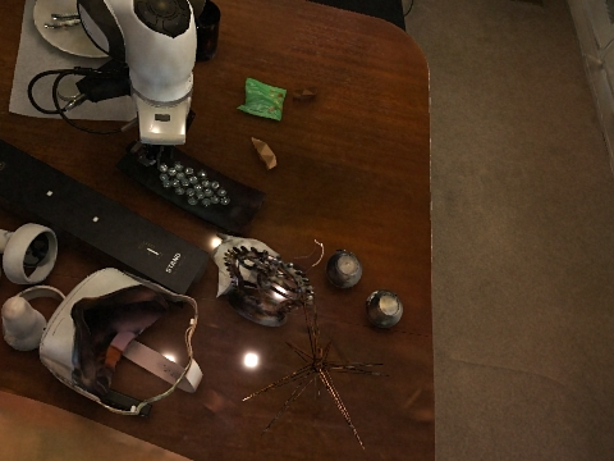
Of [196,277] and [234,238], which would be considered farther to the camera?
[234,238]

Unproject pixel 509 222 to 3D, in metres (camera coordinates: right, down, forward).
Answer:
(0.818, -0.033, 2.128)

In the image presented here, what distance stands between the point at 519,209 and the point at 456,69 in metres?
0.73

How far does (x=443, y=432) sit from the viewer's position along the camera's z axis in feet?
5.57

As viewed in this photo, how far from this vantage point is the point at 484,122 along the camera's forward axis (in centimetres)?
233.4

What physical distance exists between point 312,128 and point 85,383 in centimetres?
64.6

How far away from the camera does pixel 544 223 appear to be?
2.17 metres

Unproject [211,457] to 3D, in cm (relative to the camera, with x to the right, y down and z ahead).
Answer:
(-14.3, 34.0, 77.8)

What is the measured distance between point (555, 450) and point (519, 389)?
21.3 cm

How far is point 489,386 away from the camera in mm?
1805

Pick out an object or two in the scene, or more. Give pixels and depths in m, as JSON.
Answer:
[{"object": "openwork metal sculpture", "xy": [267, 315], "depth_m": 0.865}, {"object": "dark tray", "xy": [242, 211], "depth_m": 0.938}, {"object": "vr headset", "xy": [78, 361], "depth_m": 0.699}, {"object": "green packet", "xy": [267, 99], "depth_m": 1.067}]

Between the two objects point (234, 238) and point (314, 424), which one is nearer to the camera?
point (314, 424)

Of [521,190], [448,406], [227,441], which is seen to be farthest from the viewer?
[521,190]

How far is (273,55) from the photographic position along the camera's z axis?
1.14 meters

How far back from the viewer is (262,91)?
3.518 feet

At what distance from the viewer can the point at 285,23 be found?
119.1 centimetres

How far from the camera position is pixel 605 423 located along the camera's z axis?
184.9 centimetres

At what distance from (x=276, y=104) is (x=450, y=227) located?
3.917 feet
